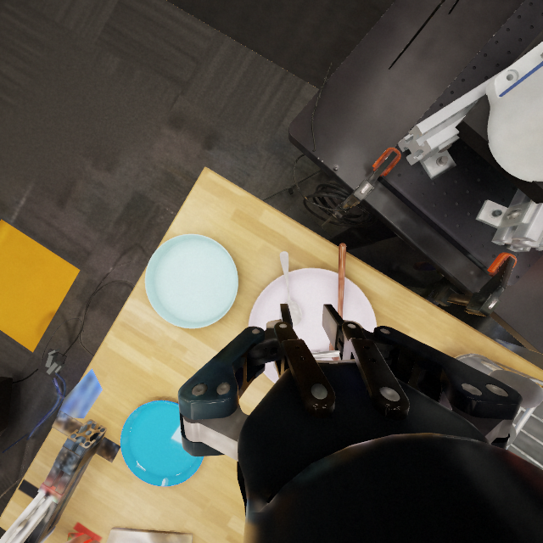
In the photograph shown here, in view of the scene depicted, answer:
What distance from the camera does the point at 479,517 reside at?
0.083 feet

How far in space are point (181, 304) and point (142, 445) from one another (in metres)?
0.31

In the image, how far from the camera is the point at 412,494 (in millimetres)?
29

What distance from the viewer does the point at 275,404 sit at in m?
0.07

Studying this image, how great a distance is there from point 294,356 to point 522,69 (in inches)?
18.02

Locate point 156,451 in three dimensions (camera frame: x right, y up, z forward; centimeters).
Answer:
(-24.0, -37.7, 39.1)

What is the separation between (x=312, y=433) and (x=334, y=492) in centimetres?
3.2

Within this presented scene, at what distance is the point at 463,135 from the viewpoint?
0.865 feet

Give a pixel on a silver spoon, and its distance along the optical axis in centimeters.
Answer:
(294,315), 37.4 centimeters

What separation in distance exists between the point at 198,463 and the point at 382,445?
526mm

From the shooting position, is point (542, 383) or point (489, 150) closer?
point (489, 150)

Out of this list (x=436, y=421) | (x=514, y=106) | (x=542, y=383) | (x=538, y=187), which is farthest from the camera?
(x=542, y=383)

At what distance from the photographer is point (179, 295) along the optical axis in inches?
15.17

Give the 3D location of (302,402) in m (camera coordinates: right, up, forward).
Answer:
(0.012, -0.050, 0.071)

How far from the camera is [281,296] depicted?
14.85 inches

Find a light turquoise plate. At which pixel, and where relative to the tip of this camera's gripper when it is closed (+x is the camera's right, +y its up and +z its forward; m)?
(185, 280), offset (-0.207, 0.020, 0.214)

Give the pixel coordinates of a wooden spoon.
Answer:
[341, 266]

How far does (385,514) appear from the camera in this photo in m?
0.03

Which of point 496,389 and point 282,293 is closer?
point 496,389

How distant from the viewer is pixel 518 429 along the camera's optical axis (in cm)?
24.9
